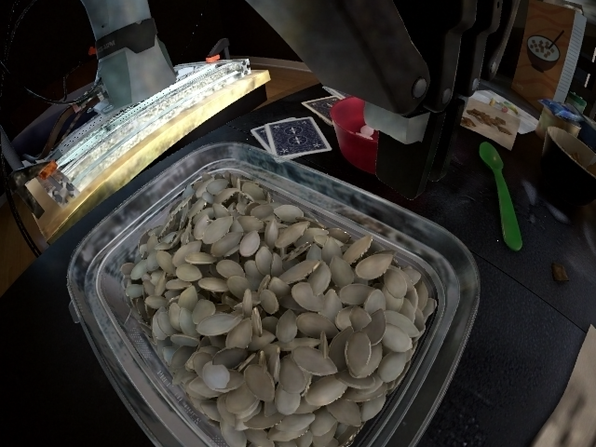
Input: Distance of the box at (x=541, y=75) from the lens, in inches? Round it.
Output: 14 inches
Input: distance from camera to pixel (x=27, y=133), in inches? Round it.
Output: 15 inches
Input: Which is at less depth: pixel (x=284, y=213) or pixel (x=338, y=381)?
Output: pixel (x=338, y=381)
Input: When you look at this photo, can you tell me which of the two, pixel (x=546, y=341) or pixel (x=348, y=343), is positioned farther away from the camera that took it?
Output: pixel (x=546, y=341)
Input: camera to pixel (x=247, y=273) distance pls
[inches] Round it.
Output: 5 inches
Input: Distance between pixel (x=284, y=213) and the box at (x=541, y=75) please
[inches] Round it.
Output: 29 inches
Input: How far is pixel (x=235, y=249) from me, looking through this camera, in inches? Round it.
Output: 5 inches
